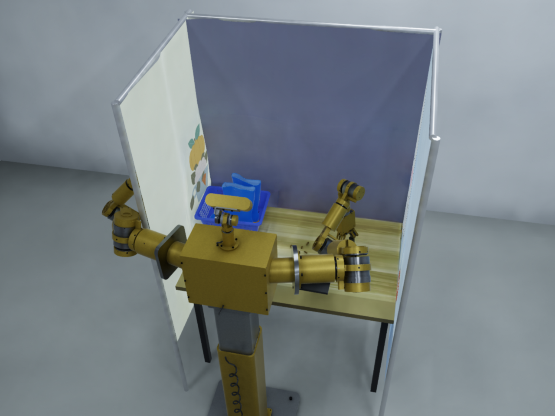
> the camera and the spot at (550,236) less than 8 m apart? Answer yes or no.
Yes.
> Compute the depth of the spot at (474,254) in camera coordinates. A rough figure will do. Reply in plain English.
3.6 m.
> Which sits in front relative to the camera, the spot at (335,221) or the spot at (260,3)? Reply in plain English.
The spot at (335,221), it seems.
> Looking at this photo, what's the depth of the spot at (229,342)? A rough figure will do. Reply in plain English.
It's roughly 2.1 m from the lens.
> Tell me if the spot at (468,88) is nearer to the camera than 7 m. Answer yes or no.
Yes.
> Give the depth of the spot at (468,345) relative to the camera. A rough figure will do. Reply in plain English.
About 3.0 m.
